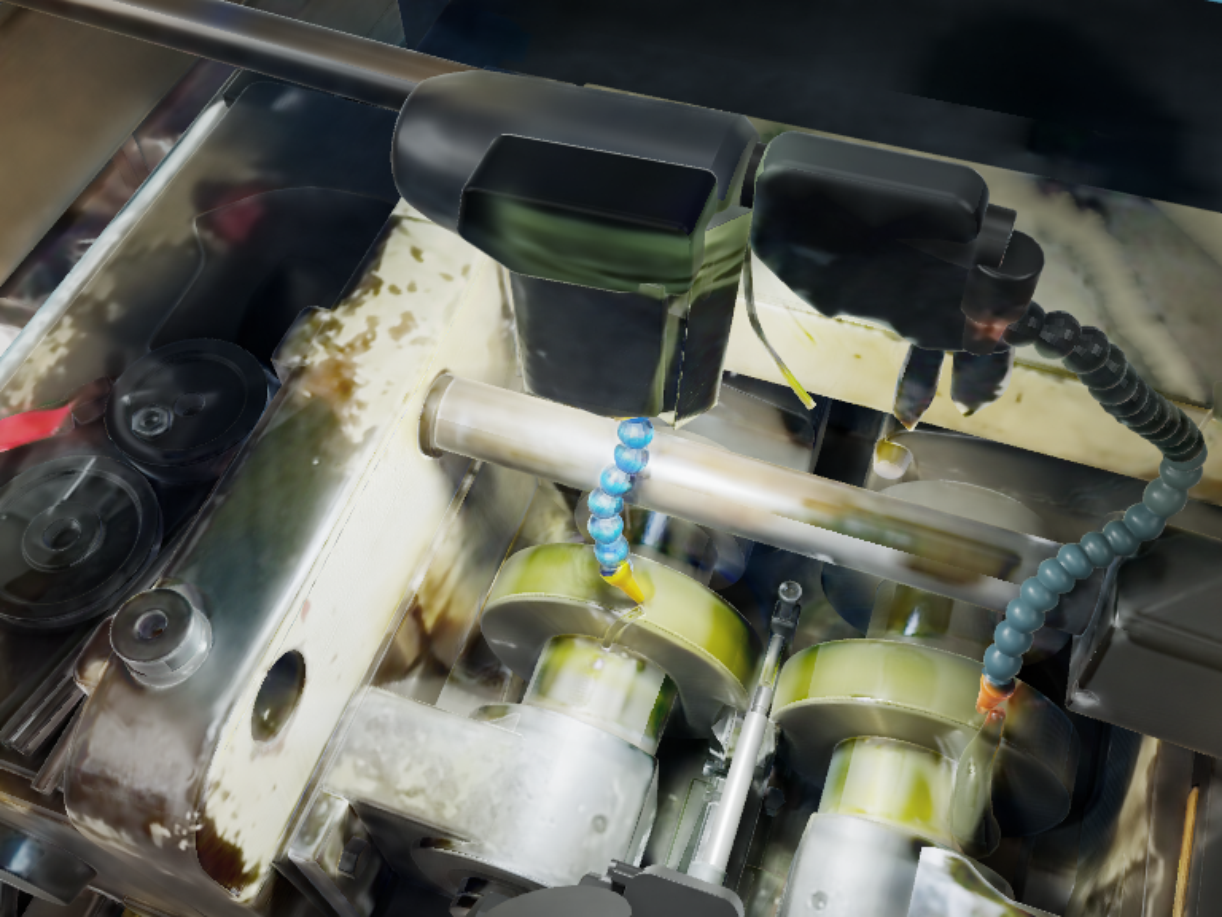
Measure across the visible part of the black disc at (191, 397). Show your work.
Actual size ≈ 8.8 cm
Opposite edges: (137, 467), (233, 344)
Apparent size = √((233 - 137)² + (467 - 344)²) = 156 px
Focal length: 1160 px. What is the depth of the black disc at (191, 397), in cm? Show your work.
Depth = focal length × actual size / apparent size = 1160 × 8.8 / 156 = 65.4 cm
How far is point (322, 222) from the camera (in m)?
0.709
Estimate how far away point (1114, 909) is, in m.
0.558
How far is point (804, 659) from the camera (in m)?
0.625
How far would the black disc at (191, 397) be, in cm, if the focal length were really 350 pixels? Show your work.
Depth = focal length × actual size / apparent size = 350 × 8.8 / 156 = 19.7 cm
